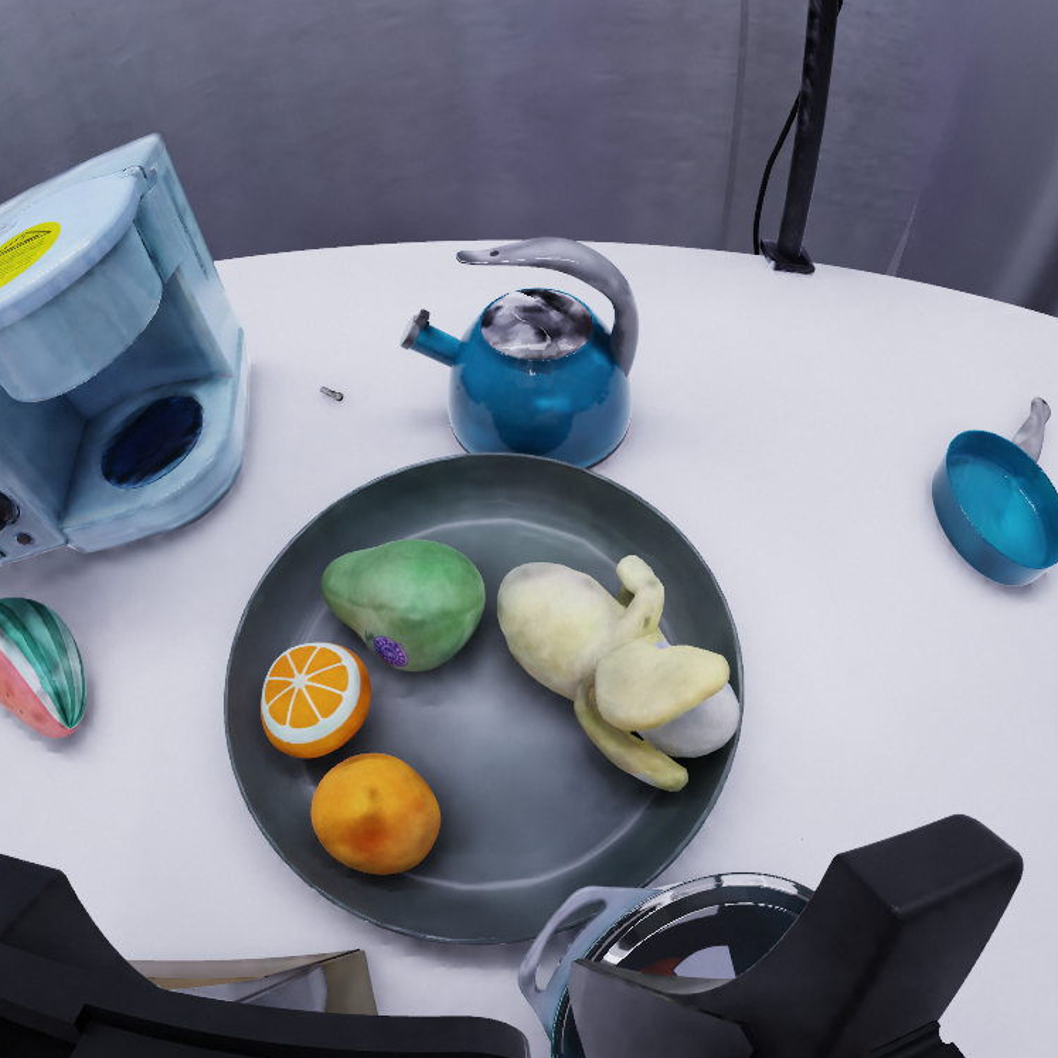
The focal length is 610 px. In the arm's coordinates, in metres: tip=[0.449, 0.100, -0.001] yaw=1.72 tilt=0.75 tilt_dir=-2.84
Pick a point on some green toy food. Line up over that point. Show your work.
Green toy food: pixel (385, 587)
Where the gripper would land: (480, 943)
Gap right in the image ≈ -0.033 m
Gap up in the image ≈ 0.155 m
Image right, in the arm's axes = (cos(yaw), sin(yaw)) = (cos(1.72), sin(1.72)) = (-0.149, 0.989)
Image up, in the arm's axes = (-sin(yaw), cos(yaw)) = (-0.989, -0.149)
Move = gap right × image right + gap up × image up = -0.033 × (-0.149, 0.989) + 0.155 × (-0.989, -0.149) = (-0.148, -0.056) m
Goal = tip + move = (0.449, 0.100) + (-0.148, -0.056) = (0.301, 0.044) m
Distance to move = √((-0.148)² + (-0.056)²) = 0.158 m
Lined up to begin with (within 0.02 m)? 0.158 ≥ 0.02, so no
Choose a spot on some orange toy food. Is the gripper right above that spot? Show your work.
Orange toy food: pixel (366, 806)
Where the gripper would land: (480, 943)
Gap right in the image ≈ -0.043 m
Gap up in the image ≈ 0.058 m
Image right, in the arm's axes = (cos(yaw), sin(yaw)) = (cos(1.72), sin(1.72)) = (-0.149, 0.989)
Image up, in the arm's axes = (-sin(yaw), cos(yaw)) = (-0.989, -0.149)
Move = gap right × image right + gap up × image up = -0.043 × (-0.149, 0.989) + 0.058 × (-0.989, -0.149) = (-0.051, -0.051) m
Goal = tip + move = (0.449, 0.100) + (-0.051, -0.051) = (0.398, 0.049) m
Distance to move = √((-0.051)² + (-0.051)²) = 0.072 m
Lined up (within 0.02 m)? 0.072 ≥ 0.02, so no
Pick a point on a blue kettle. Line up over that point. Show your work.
Blue kettle: pixel (530, 410)
Where the gripper would land: (480, 943)
Gap right in the image ≈ 0.043 m
Gap up in the image ≈ 0.265 m
Image right, in the arm's axes = (cos(yaw), sin(yaw)) = (cos(1.72), sin(1.72)) = (-0.149, 0.989)
Image up, in the arm's axes = (-sin(yaw), cos(yaw)) = (-0.989, -0.149)
Move = gap right × image right + gap up × image up = 0.043 × (-0.149, 0.989) + 0.265 × (-0.989, -0.149) = (-0.268, 0.003) m
Goal = tip + move = (0.449, 0.100) + (-0.268, 0.003) = (0.181, 0.103) m
Distance to move = √((-0.268)² + 0.003²) = 0.268 m
Lined up to begin with (within 0.02 m)? 0.268 ≥ 0.02, so no
